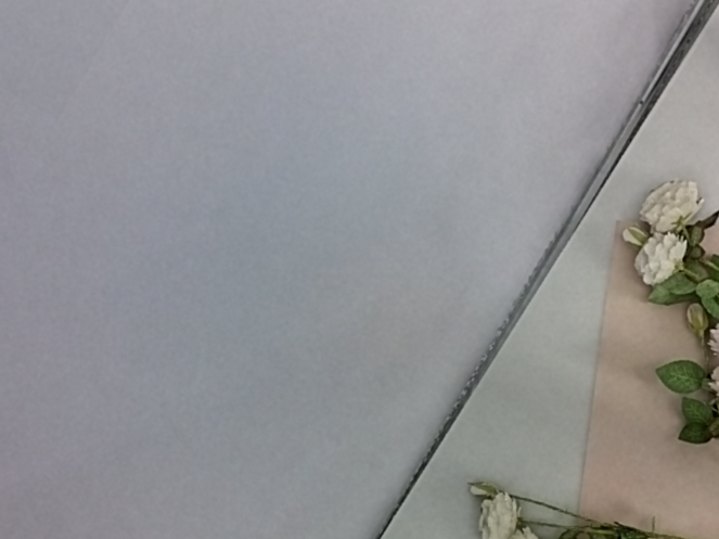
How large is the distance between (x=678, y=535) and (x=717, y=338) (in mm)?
225

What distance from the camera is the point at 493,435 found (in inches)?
39.08

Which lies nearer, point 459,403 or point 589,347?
point 589,347

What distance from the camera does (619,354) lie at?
37.57 inches

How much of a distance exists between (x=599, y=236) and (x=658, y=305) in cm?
11.5

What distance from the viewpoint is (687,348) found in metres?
0.93

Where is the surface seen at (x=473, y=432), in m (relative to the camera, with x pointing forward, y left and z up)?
(1.004, -0.145, -0.206)

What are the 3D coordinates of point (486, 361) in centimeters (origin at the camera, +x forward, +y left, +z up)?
(104.9, -16.8, -12.2)

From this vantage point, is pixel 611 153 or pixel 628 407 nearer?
pixel 628 407

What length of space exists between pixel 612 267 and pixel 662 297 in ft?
0.26

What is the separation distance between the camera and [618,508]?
910 mm

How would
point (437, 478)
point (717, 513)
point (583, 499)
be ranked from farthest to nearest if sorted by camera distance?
1. point (437, 478)
2. point (583, 499)
3. point (717, 513)

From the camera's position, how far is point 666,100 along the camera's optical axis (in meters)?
1.01

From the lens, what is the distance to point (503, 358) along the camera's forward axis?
1013mm

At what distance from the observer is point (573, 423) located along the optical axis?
0.96 m

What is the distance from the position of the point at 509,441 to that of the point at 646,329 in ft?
0.71

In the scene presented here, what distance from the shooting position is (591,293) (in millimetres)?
989
